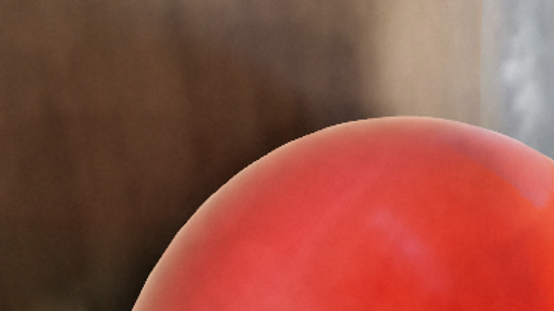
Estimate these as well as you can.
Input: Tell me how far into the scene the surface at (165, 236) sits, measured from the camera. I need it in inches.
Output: About 5 inches.
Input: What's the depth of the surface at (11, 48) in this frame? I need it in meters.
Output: About 0.10 meters.
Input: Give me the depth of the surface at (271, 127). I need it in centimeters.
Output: About 12 centimeters.
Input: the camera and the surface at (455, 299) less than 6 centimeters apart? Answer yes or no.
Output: No.
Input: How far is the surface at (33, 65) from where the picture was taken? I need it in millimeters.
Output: About 106 millimeters.
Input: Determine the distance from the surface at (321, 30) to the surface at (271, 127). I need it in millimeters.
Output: About 12 millimeters.
